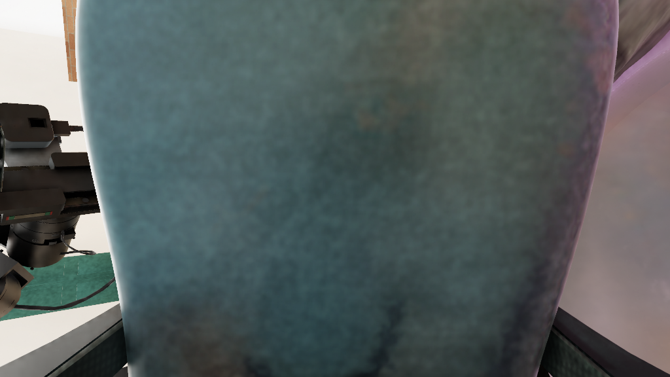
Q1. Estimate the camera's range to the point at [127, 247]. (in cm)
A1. about 6.5 cm

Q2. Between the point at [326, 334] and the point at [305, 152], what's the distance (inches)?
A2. about 1.3 in

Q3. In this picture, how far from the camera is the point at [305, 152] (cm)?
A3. about 6.2 cm

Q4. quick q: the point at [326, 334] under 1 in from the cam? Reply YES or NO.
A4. NO

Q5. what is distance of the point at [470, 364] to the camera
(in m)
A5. about 0.065 m

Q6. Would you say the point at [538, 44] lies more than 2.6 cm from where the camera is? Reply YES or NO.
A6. YES

